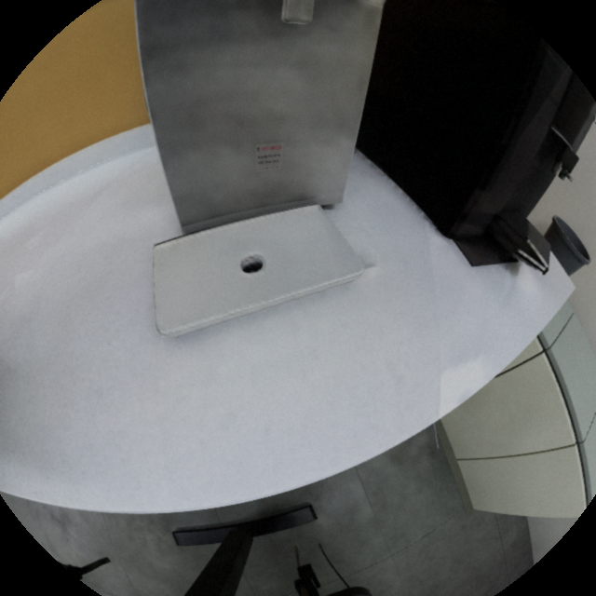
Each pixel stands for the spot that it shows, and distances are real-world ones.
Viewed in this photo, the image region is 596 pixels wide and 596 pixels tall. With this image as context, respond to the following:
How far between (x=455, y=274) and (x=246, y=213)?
0.25 metres

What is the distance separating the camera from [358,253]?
24.9 centimetres

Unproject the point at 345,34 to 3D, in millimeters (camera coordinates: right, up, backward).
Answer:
(37, 202, -108)

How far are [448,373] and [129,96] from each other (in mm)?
678

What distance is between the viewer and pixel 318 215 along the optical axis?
0.791 ft

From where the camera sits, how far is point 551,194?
1.614ft

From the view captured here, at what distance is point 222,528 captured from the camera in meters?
0.61

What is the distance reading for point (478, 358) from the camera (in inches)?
7.56

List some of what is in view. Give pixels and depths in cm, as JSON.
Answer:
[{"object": "rectangular slab", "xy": [203, 261], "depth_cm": 20.0}]

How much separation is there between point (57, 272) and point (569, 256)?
1.08m

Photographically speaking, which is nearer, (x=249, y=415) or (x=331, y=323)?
(x=249, y=415)

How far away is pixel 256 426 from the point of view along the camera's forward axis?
15.5 cm

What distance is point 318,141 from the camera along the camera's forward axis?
193mm

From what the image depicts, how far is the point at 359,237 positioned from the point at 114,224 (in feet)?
1.04

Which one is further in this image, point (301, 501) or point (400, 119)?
point (301, 501)

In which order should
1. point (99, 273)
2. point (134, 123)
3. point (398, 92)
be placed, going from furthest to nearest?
point (134, 123) → point (398, 92) → point (99, 273)

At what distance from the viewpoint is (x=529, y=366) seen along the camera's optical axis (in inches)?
18.84

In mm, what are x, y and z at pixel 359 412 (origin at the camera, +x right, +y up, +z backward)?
(46, -84, -165)
